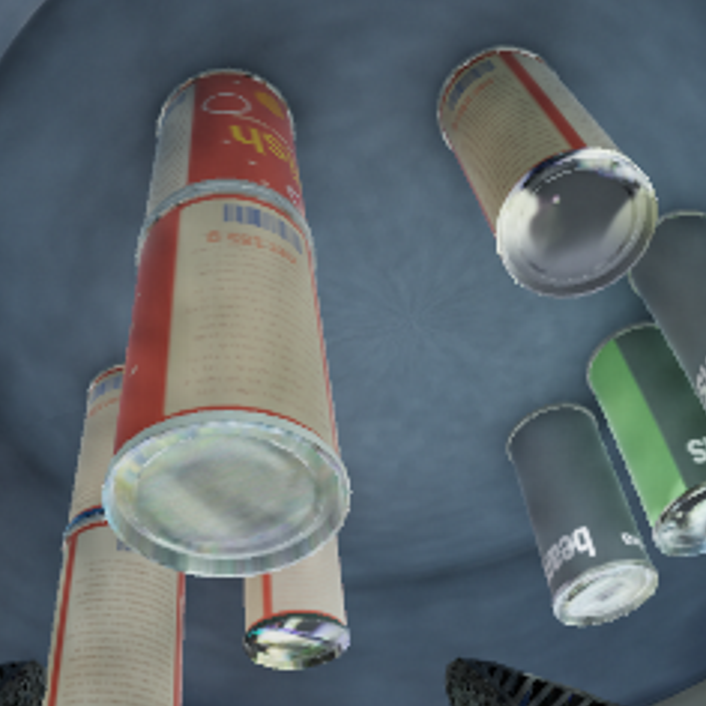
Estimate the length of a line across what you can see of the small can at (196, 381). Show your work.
Real size ≈ 4.4 cm
Endpoints: (123, 381), (328, 381)
Size in pixels = 328 − 123 = 205 px
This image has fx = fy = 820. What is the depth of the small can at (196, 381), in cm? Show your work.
Depth = focal length × real size / size in pixels = 820 × 4.4 / 205 = 17.6 cm
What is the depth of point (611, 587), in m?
0.339
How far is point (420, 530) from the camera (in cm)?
46.4
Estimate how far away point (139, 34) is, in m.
0.271
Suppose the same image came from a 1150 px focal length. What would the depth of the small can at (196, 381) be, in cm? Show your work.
Depth = focal length × real size / size in pixels = 1150 × 4.4 / 205 = 24.7 cm
